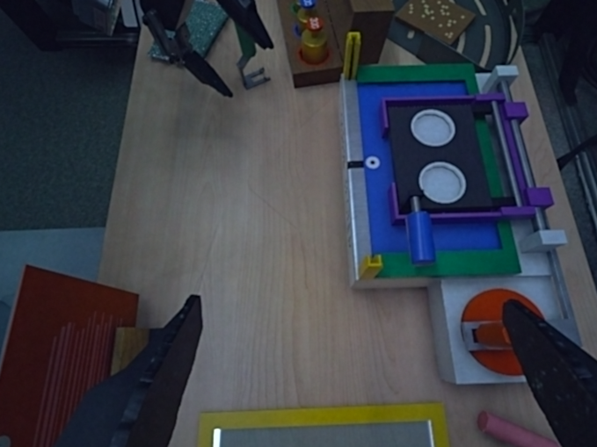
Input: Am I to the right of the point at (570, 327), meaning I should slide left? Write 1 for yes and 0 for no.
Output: 0
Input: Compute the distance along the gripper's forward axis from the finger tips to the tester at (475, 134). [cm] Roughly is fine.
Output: Around 26 centimetres.
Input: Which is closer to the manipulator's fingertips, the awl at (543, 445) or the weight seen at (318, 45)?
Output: The awl.
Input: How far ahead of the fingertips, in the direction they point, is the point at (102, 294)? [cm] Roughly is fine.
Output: Around 12 centimetres.
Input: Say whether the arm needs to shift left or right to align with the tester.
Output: Right.
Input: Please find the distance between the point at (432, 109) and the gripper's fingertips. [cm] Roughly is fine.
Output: Around 31 centimetres.
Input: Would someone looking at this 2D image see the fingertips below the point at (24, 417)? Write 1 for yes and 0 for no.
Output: 0.
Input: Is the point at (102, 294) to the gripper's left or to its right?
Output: Left.
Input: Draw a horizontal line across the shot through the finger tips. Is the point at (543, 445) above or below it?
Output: Below.
